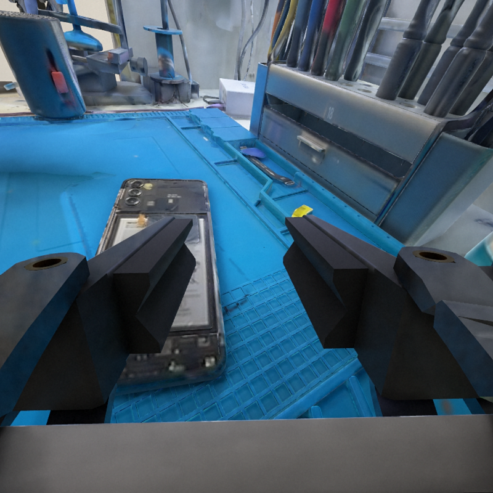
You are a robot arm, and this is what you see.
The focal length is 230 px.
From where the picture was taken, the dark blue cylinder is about 11.0 in away.
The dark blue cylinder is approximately 2.6 in in width.
